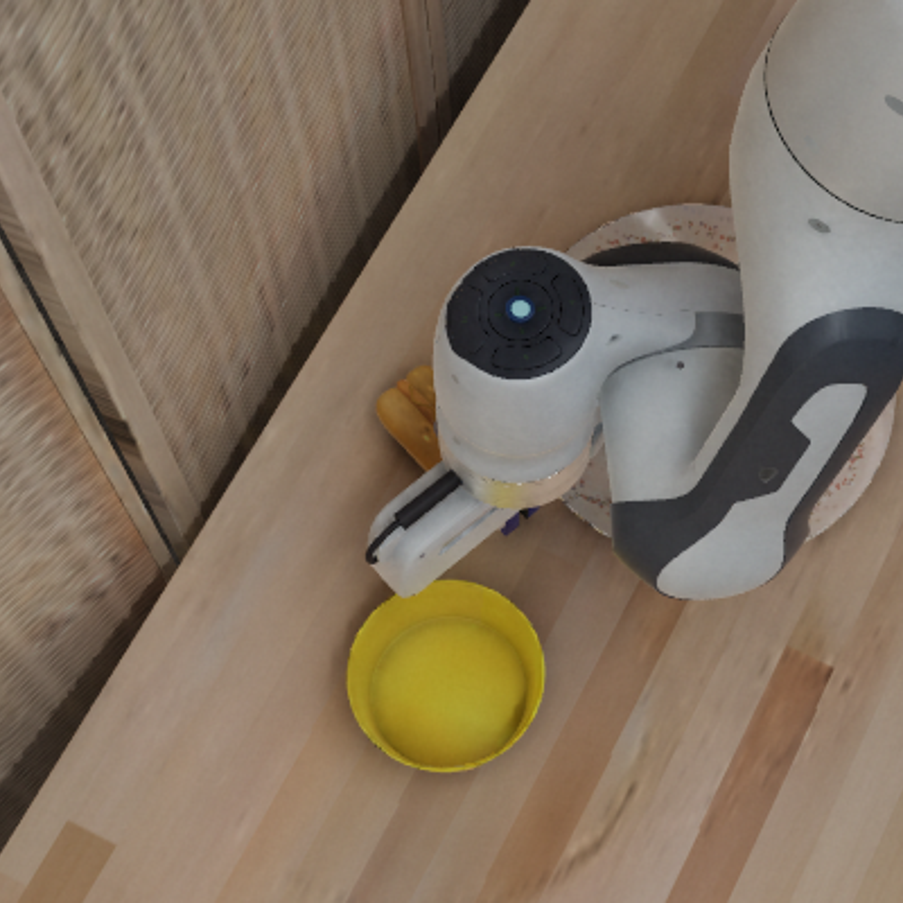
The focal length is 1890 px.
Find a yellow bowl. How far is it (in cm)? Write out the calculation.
Pixel: (439, 712)
Endpoints: (345, 676), (544, 676)
Apparent size = 544 − 345 = 199 px
True size ≈ 11.7 cm
Depth = focal length × true size / apparent size = 1890 × 11.7 / 199 = 111.1 cm
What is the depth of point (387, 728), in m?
1.158
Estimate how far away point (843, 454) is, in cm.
87.2
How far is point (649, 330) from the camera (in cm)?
94.0
